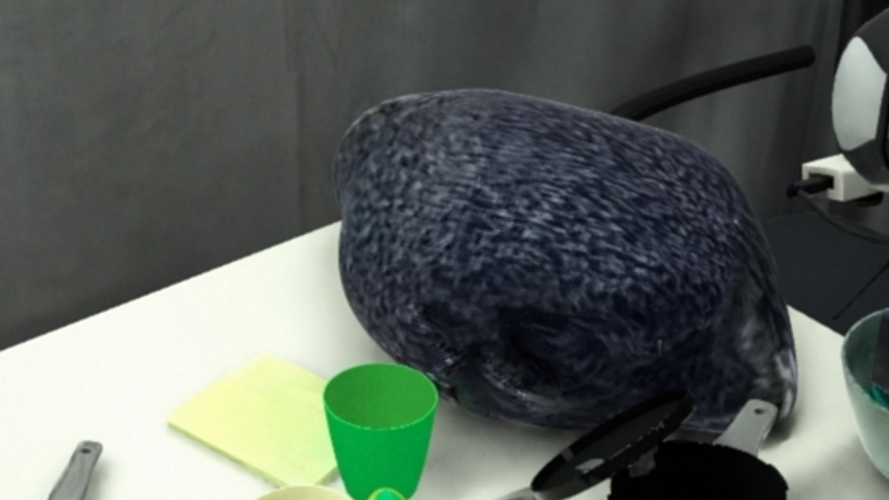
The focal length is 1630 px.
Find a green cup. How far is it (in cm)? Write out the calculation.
Location: (378, 447)
Endpoints: (330, 438), (432, 427)
Size in the image = sqrt((432 - 330)**2 + (438 - 427)**2) = 103 px
Actual size ~ 6.9 cm
Distance from the camera = focal length * actual size / size in the image = 1630 * 6.9 / 103 = 109.2 cm
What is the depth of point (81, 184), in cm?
154.2
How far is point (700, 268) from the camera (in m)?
1.155
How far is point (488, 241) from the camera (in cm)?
112.0
